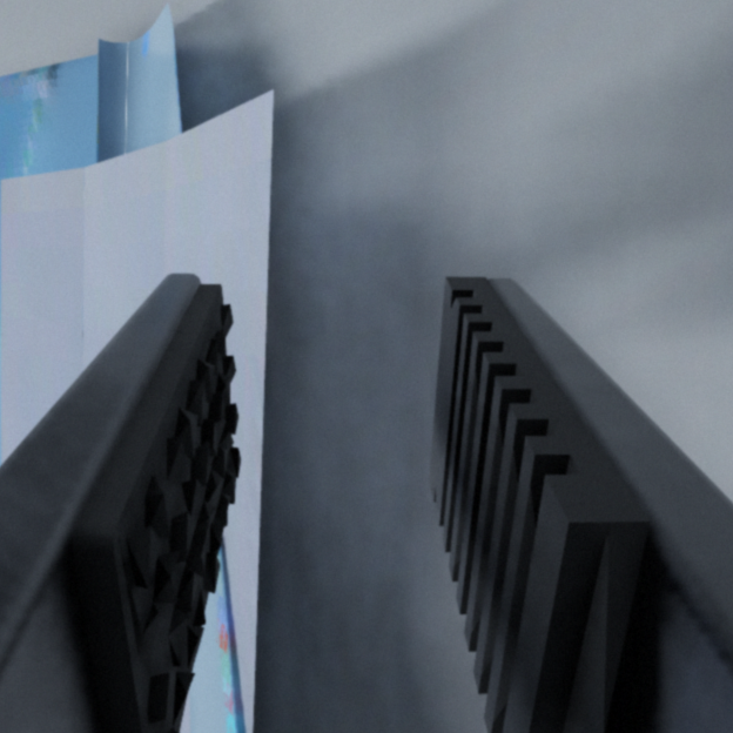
Which one is closer to the lens, the point at <14, 231> or the point at <484, 5>, in this image?
The point at <484, 5>
What is the direct line distance between the point at <14, 231> and the point at <484, 5>?
Roughly 13.0cm
Tell me the distance from the viewpoint to the point at <396, 350>.
Roughly 12.4cm
Please report the distance between the lens and the point at <466, 223>.
Roughly 11.6cm
Along the viewing direction, how far away is the point at <482, 54>?
Roughly 11.3cm
From the camera's point of view, is the point at <691, 61> more than 20cm away? Reply YES or NO.
NO
